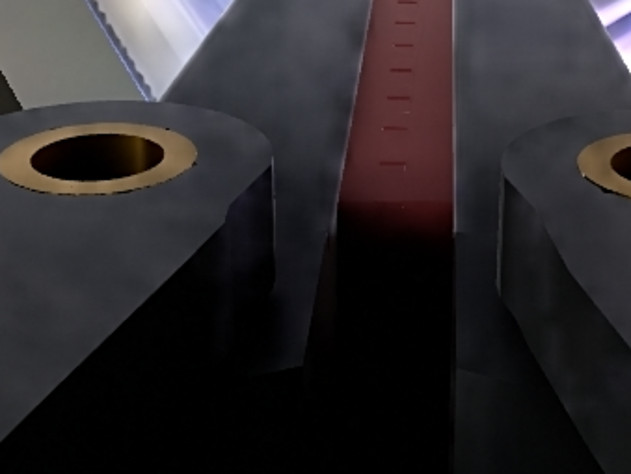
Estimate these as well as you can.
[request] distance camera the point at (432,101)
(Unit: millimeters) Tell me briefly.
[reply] It's about 68 millimeters away.
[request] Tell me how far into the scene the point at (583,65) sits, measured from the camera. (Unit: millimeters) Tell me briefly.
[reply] 70 millimeters or so.
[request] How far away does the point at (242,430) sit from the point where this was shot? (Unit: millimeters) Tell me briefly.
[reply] Estimated at 44 millimeters.
